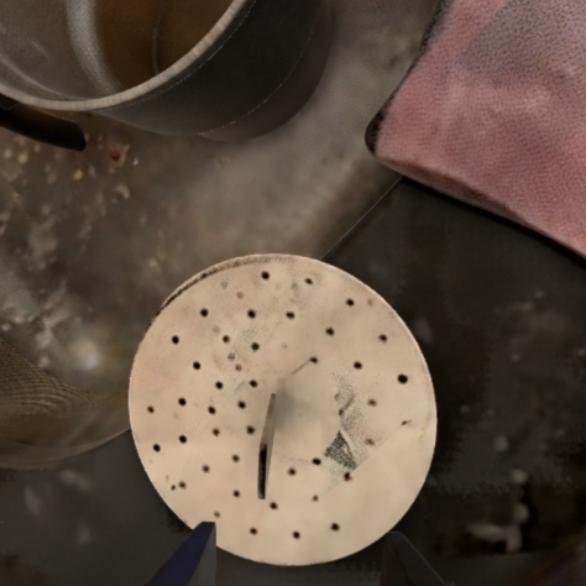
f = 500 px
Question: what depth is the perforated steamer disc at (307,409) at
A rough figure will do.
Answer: 18cm.

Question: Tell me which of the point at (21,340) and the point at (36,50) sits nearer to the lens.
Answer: The point at (36,50).

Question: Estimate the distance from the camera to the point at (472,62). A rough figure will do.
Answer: 14cm.

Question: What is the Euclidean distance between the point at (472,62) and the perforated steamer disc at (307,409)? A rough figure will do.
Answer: 13cm.

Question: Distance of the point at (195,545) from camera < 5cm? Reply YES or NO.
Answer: NO.

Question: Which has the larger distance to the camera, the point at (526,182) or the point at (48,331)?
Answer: The point at (48,331).

